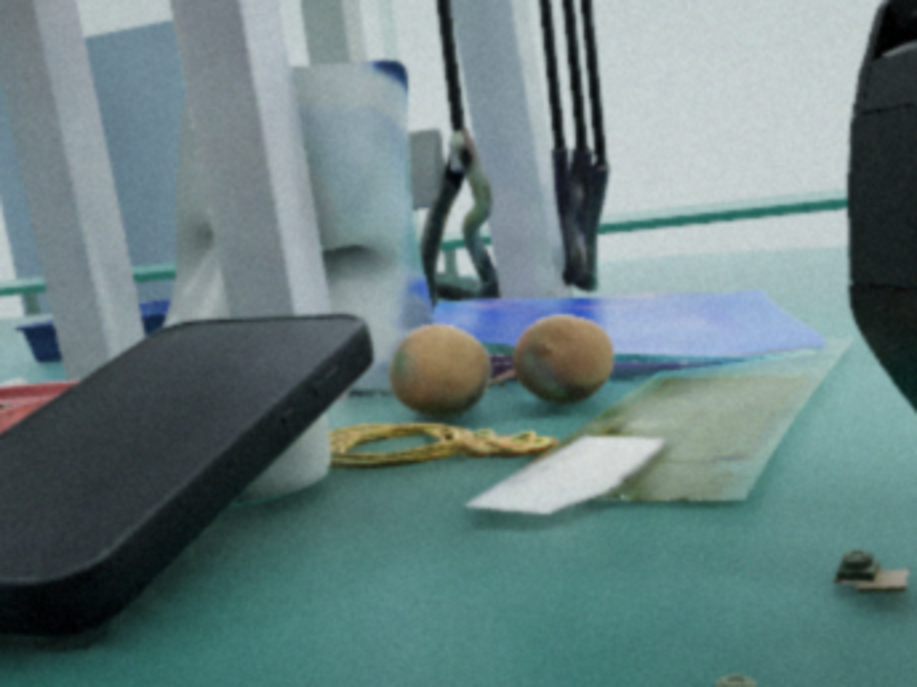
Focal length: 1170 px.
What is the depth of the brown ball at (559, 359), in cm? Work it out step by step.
Real size ~ 3.8 cm
Edge pixels: (512, 359), (613, 359)
Size in pixels = 613 - 512 = 101 px
Distance from the camera = focal length * real size / size in pixels = 1170 * 3.8 / 101 = 44.0 cm
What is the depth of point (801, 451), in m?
0.345
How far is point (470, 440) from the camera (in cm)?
39.1
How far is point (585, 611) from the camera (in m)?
0.234
